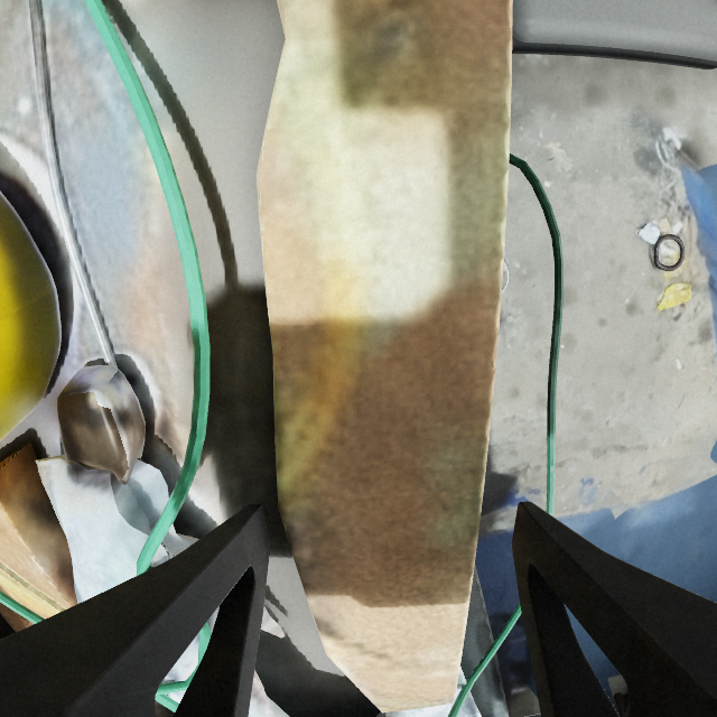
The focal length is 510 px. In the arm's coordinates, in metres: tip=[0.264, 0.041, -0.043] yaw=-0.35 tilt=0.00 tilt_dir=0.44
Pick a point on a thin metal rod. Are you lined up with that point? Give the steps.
Thin metal rod: at (43, 93)
Where the gripper would land: (389, 495)
Error right in the picture ~ -0.074 m
Error up in the picture ~ 0.100 m
Picture right, in the arm's axes = (cos(yaw), sin(yaw)) = (cos(-0.35), sin(-0.35)) = (0.939, -0.343)
Picture up, in the arm's axes = (-sin(yaw), cos(yaw)) = (0.343, 0.939)
Move = error right * picture right + error up * picture up = -0.074 * (0.939, -0.343) + 0.100 * (0.343, 0.939) = (-0.035, 0.119) m
Goal = tip + move = (0.264, 0.041) + (-0.035, 0.119) = (0.229, 0.160) m
Distance to move = sqrt((-0.035)**2 + 0.119**2) = 0.124 m
Lined up (within 0.02 m)? 0.124 >= 0.02, so no
